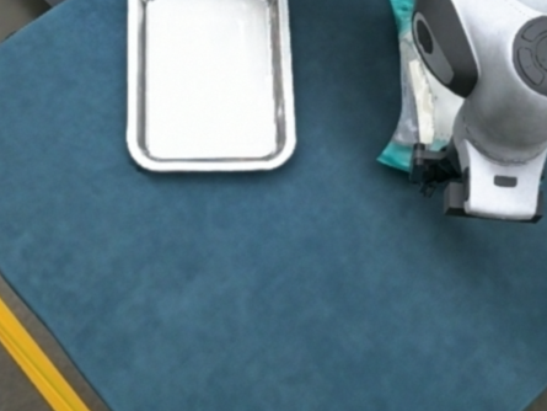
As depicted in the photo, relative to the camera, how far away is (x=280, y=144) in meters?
1.20

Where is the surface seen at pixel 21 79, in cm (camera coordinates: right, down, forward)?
(-29.4, -14.7, 122.4)

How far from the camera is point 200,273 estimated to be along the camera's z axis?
1.15 metres

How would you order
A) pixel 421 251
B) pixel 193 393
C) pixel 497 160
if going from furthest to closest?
1. pixel 421 251
2. pixel 193 393
3. pixel 497 160

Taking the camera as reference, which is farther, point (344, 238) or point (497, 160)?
point (344, 238)

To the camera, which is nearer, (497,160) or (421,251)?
(497,160)

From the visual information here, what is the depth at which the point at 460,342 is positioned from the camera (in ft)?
3.73

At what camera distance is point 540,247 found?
1.18 metres

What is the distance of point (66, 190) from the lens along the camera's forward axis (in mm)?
1176

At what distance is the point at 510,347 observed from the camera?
3.734 feet

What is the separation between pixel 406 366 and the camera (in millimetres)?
1124

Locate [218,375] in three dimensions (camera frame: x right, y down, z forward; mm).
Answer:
(-58, 179, 1109)

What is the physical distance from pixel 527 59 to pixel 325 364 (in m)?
0.42

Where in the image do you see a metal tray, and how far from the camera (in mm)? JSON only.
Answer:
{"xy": [202, 35], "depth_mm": 1257}

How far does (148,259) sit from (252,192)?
5.50 inches

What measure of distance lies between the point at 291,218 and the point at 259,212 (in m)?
0.04

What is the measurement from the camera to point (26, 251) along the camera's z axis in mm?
1147

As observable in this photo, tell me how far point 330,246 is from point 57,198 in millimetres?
309
